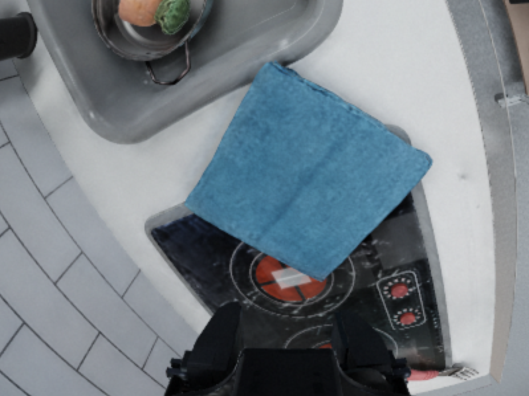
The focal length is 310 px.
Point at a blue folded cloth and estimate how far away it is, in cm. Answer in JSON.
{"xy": [305, 176], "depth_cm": 17.0}
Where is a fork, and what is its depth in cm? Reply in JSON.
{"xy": [428, 374], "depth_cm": 25.6}
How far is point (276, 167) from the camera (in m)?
0.169
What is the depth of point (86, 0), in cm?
17.1
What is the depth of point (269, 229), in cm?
19.2
